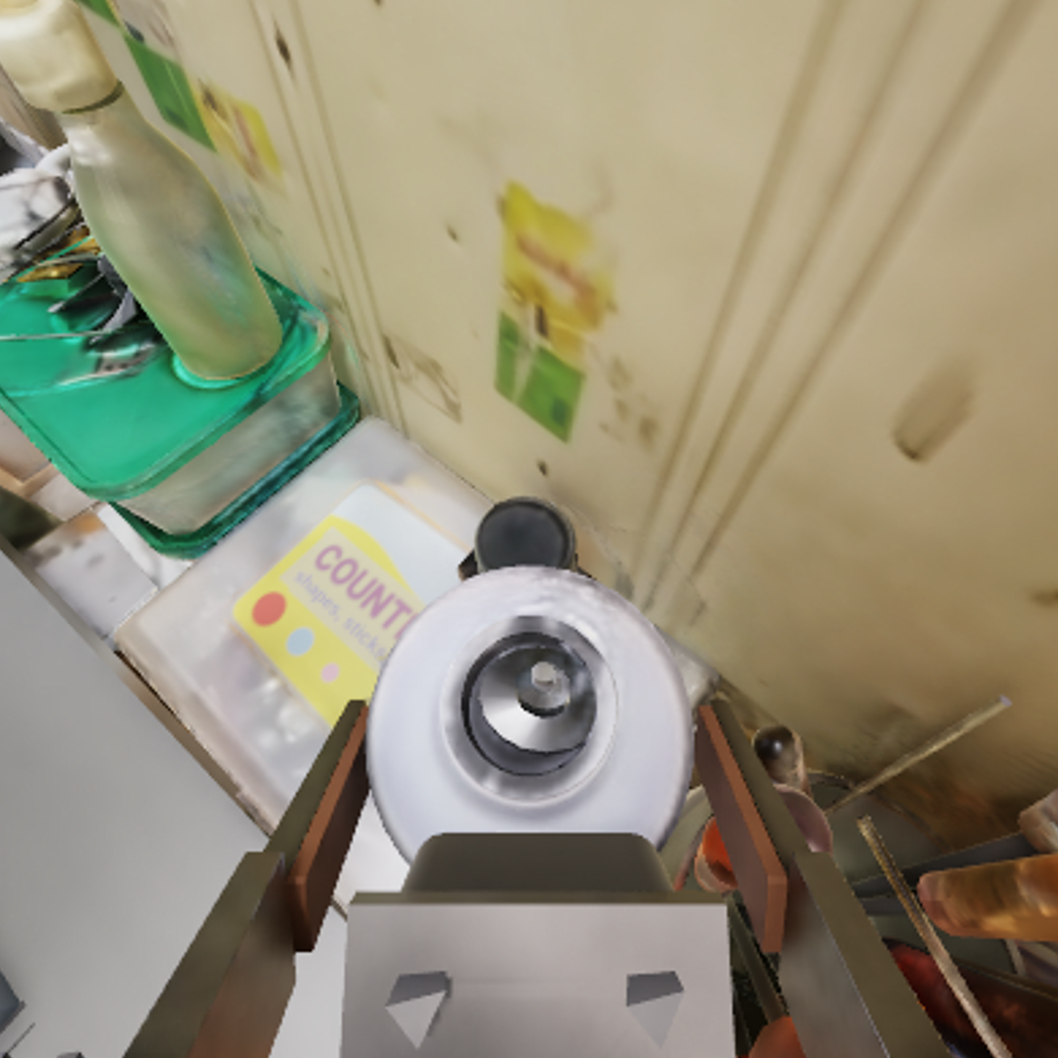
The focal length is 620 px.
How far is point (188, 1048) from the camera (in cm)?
7.3
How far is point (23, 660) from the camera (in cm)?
34.0
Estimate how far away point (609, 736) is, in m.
0.115
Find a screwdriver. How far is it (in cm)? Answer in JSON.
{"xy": [1029, 899], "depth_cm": 17.5}
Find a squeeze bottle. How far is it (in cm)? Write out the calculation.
Pixel: (212, 272)
Edges: (84, 108), (258, 368)
Apparent span = sqrt((258 - 84)**2 + (368 - 108)**2) = 313 px
Actual span ~ 12.9 cm
Distance from the camera = focal length * actual span / apparent span = 620 * 12.9 / 313 = 25.6 cm
